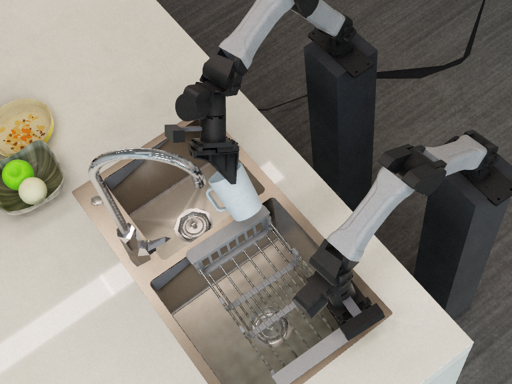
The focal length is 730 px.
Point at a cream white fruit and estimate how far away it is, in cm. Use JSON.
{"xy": [32, 194], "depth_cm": 178.5}
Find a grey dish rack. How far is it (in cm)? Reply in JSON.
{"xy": [334, 339], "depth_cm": 158.1}
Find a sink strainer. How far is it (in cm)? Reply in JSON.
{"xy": [198, 224], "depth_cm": 200.1}
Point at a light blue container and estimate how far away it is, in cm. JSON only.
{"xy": [239, 201], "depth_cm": 164.6}
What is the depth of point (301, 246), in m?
1.835
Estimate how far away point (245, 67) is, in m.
1.540
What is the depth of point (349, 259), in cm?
138.4
